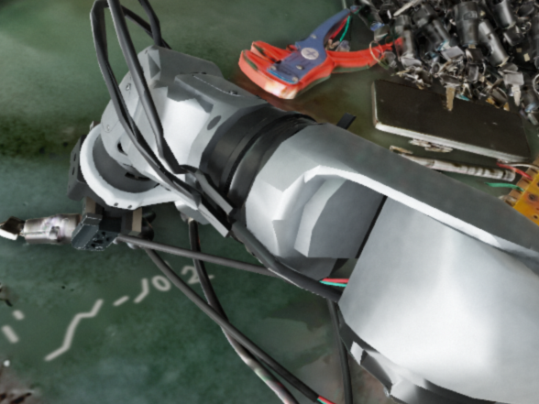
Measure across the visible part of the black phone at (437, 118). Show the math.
Actual size ≈ 17.5 cm
Endpoints: (372, 102), (527, 141)
Size in pixels = √((527 − 372)² + (141 − 102)²) = 160 px
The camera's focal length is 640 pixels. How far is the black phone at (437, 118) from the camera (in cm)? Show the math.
Depth = focal length × actual size ÷ size in pixels = 640 × 17.5 ÷ 160 = 70.0 cm
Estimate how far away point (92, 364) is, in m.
0.470
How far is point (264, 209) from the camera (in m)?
0.241
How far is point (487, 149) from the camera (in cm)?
68.1
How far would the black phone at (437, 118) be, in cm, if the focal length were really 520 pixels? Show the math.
Depth = focal length × actual size ÷ size in pixels = 520 × 17.5 ÷ 160 = 56.9 cm
